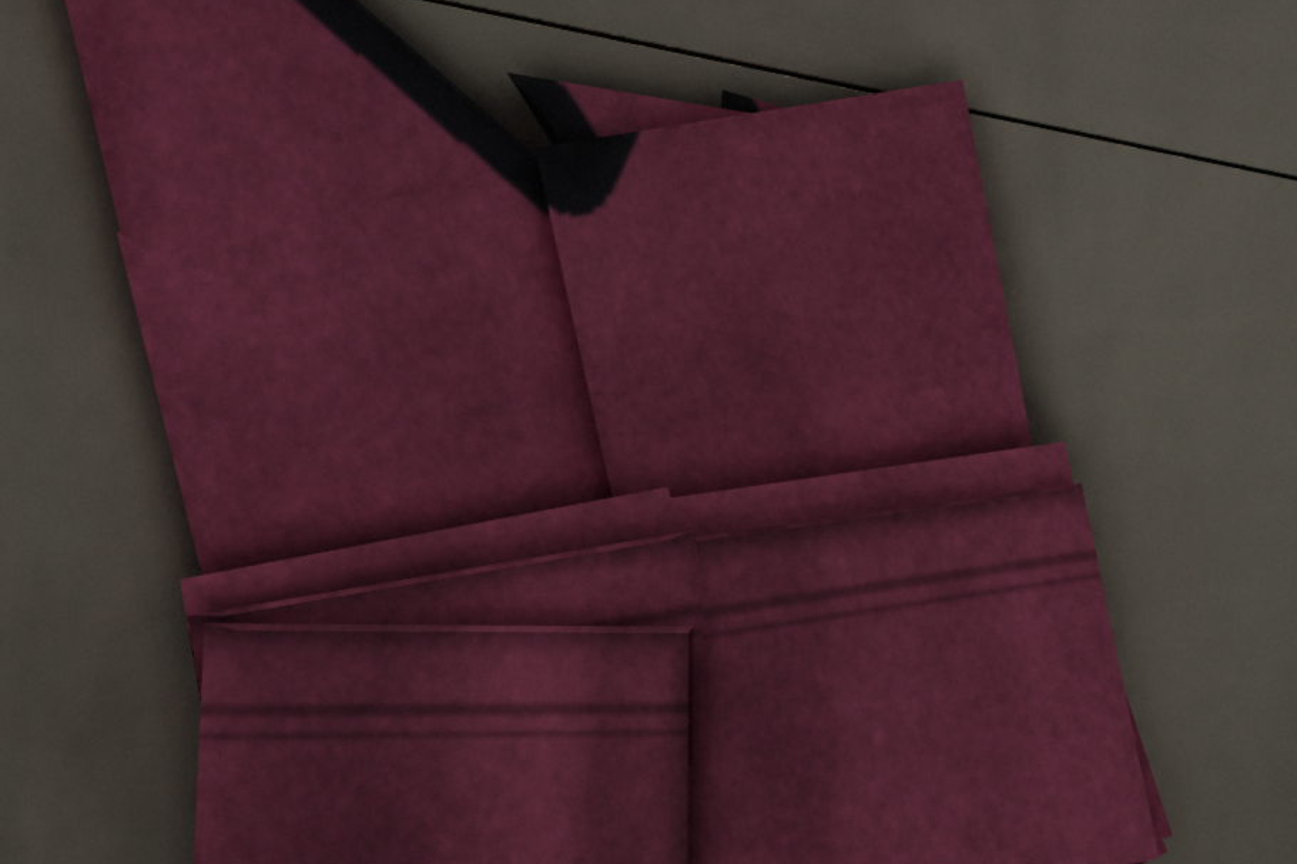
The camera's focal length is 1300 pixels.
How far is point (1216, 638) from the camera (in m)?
0.308
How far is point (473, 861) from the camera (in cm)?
22.5
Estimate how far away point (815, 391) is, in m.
0.263
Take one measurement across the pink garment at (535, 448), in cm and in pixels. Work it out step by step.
Actual size: about 16.9 cm
Opposite edges: (181, 492), (1021, 389)
Apparent size = sqrt((1021 - 181)^2 + (492 - 389)^2) = 846 px
